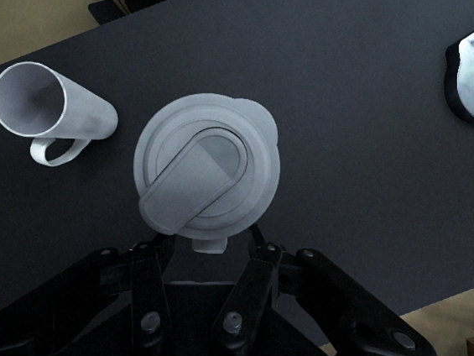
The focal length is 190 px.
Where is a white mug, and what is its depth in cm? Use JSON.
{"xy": [28, 107], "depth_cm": 25.3}
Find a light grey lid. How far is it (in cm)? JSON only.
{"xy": [227, 154], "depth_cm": 10.6}
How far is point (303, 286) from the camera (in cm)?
9.9
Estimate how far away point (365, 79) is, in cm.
34.3
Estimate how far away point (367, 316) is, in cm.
6.3
